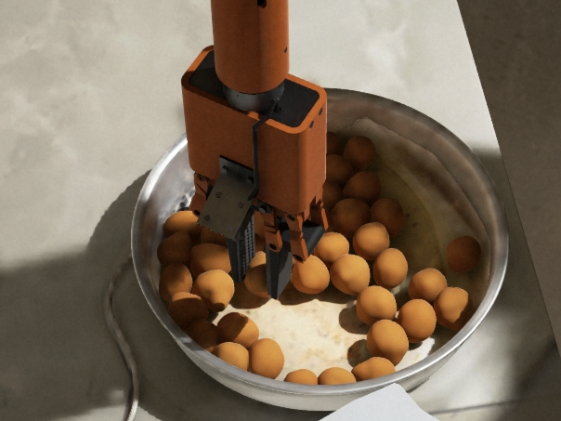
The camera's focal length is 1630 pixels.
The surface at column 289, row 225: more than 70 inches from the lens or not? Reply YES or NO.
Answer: NO
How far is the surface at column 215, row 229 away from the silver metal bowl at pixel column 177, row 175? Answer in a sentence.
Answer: The distance is about 8.9 inches.
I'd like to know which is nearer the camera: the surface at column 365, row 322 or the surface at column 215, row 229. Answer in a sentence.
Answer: The surface at column 215, row 229 is closer to the camera.
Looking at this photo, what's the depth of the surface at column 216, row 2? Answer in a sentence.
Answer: I'd estimate 35.0 inches.
